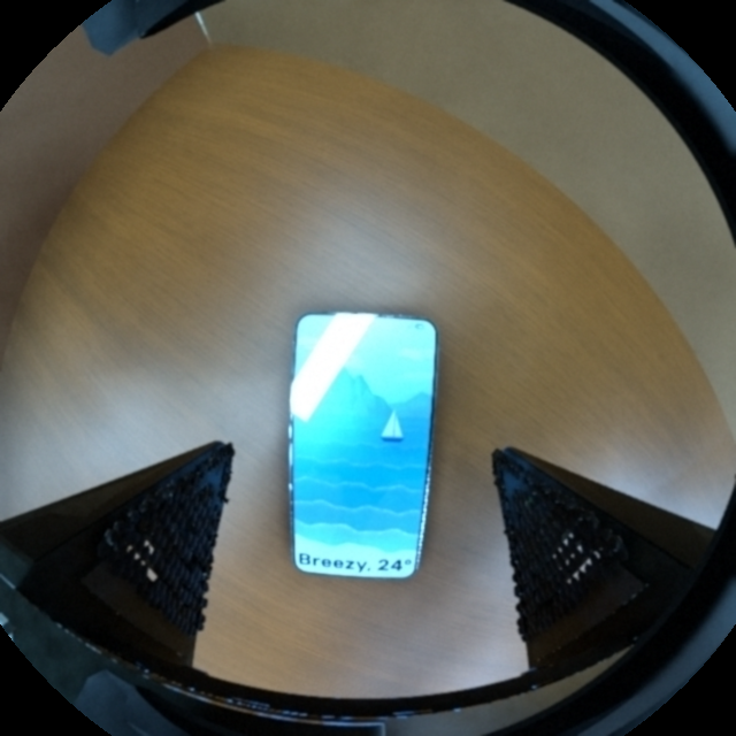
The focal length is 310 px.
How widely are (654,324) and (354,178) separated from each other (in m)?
0.241

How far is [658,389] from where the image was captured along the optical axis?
163mm

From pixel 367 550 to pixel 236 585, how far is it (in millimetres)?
98

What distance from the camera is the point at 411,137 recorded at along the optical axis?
159mm

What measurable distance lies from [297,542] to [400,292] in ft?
0.482

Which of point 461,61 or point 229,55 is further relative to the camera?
point 229,55

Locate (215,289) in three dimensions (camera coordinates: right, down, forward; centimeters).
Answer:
(-8.6, -4.4, 15.6)

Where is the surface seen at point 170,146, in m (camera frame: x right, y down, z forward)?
(-0.146, -0.164, 0.154)

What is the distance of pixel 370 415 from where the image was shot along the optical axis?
0.148 meters

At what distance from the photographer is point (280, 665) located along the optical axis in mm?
156

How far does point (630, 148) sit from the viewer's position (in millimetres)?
93

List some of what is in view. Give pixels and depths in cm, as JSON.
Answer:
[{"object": "phone", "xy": [388, 368], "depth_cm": 14.8}]

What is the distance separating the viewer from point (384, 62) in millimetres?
138

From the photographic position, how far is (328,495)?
14.8 cm

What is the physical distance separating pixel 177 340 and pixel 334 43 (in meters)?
0.236

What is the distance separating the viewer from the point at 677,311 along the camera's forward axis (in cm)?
15.4

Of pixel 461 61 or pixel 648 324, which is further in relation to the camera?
pixel 648 324

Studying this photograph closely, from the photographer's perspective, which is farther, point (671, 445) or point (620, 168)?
point (671, 445)
